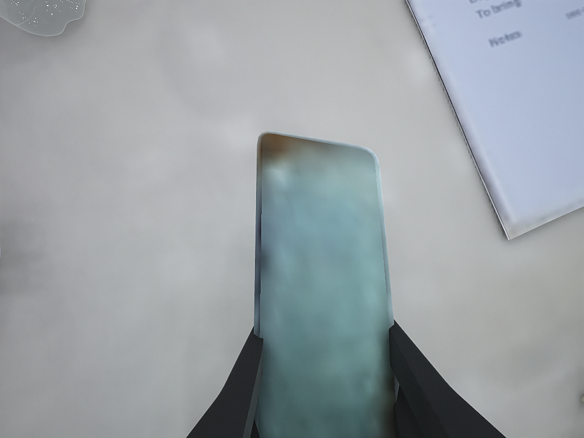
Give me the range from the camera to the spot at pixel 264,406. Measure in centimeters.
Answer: 10.6
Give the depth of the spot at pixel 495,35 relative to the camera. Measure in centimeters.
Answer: 23.5
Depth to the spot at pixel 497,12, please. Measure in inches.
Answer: 9.3
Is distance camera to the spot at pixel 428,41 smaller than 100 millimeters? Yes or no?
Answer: no
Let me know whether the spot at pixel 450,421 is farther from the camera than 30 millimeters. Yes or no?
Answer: yes
